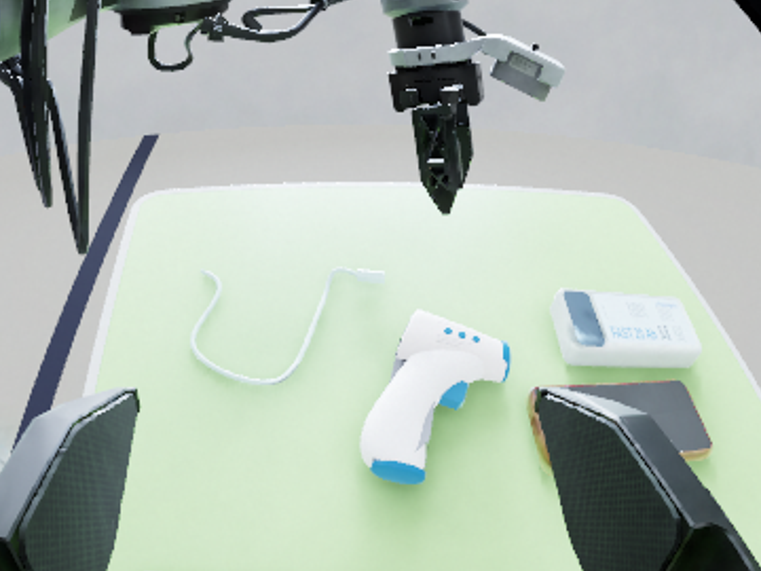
Forward distance along the gripper's pointing direction, fingertips to the white power bank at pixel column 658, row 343? [cm] Leave out the unit.
27.2
Which ways, and how much each, should the gripper shift so its fingertips land on pixel column 404, row 89? [cm]
right 5.8, up 5.6, forward 29.4
Does the white power bank lie left or right of the jaws?
right
What is the current distance between the fingertips and the white cord? [cm] Leave out the unit.
37.2
What is the lateral distance, with direction, from the gripper tips to pixel column 195, row 328? [cm]
left 10.1
What forward distance along the tool axis separates the fingertips from pixel column 195, row 328? [cm] Leave out the unit.
30.5
